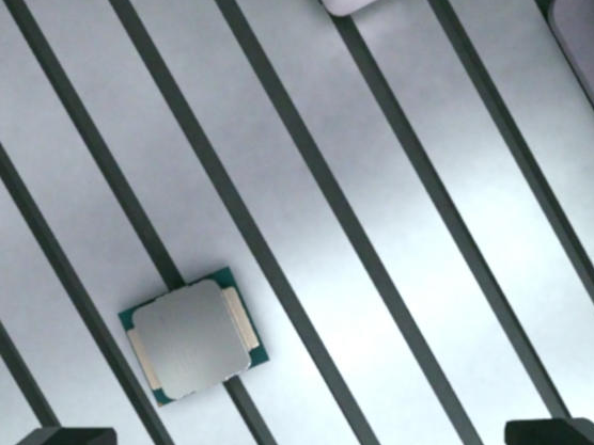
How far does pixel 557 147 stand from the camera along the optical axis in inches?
6.88

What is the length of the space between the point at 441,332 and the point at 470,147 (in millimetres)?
82

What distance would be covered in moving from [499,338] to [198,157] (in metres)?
0.156

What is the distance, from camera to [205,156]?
18.4 centimetres

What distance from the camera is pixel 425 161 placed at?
18.2 cm

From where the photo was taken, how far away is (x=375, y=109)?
175 mm

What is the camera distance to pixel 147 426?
0.184m

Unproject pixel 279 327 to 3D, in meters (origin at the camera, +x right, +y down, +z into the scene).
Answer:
(-0.008, 0.046, 0.179)

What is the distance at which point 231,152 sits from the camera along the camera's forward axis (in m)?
0.176

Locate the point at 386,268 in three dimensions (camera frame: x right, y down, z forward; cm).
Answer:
(3.9, 2.0, 17.8)

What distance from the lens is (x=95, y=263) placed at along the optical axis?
0.179 m

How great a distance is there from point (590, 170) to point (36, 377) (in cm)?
26.1

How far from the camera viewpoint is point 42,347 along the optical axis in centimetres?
18.1

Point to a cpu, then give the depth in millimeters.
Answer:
(168, 350), 174 millimeters
